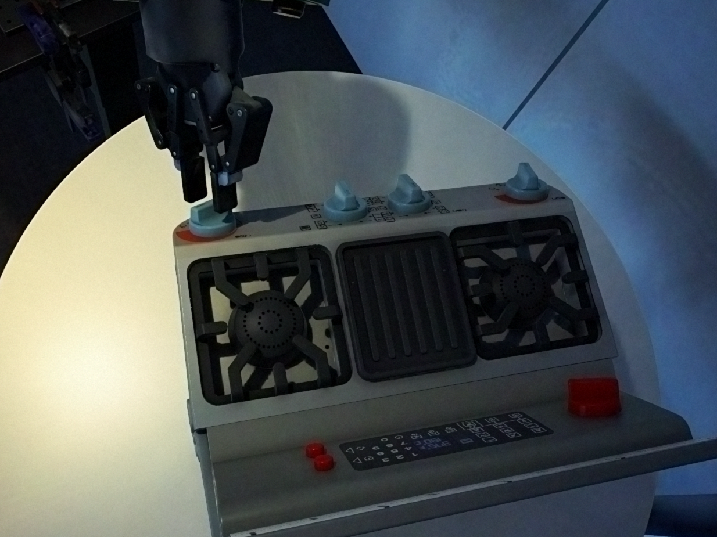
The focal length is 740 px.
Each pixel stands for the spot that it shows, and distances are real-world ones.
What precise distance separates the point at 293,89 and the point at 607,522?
749 millimetres

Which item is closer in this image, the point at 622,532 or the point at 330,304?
the point at 330,304

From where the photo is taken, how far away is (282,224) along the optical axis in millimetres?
654

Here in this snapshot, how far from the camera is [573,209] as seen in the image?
2.291ft

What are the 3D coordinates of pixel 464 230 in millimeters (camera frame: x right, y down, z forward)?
(97, -35, 678)

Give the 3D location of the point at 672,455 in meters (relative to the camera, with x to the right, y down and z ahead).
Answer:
(0.205, 0.122, 0.484)

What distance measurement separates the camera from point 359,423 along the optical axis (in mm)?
603

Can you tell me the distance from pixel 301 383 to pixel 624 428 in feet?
0.833

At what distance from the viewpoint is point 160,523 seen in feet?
2.915

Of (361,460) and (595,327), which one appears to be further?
(595,327)

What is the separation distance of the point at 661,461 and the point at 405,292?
9.65 inches

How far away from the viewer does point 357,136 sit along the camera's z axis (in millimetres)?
1096

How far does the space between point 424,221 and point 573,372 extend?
18.6 cm

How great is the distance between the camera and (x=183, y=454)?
0.917 m

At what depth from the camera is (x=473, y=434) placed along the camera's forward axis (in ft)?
1.895

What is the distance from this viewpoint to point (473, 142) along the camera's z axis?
44.48 inches

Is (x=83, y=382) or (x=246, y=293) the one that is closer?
(x=246, y=293)

